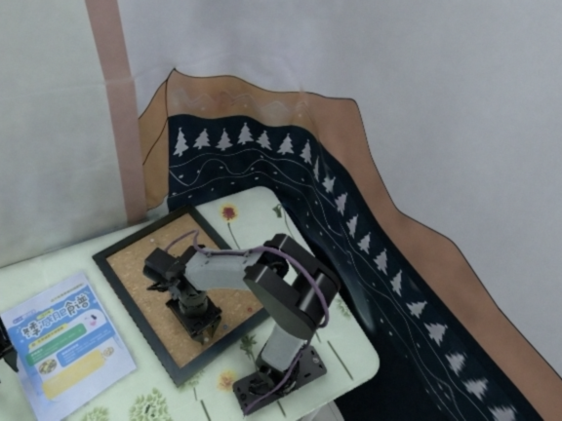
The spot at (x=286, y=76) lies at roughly 93.5 centimeters from the camera.
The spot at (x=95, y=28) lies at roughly 68.2 centimeters from the camera.
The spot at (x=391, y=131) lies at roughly 74.2 centimeters from the camera.
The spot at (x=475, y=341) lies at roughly 71.2 centimeters from the camera.
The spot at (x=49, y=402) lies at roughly 83.1 centimeters from the camera.
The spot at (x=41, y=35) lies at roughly 66.1 centimeters from the camera.
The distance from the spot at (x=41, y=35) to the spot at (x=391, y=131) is 60.3 centimeters.
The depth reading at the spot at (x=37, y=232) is 94.1 centimeters.
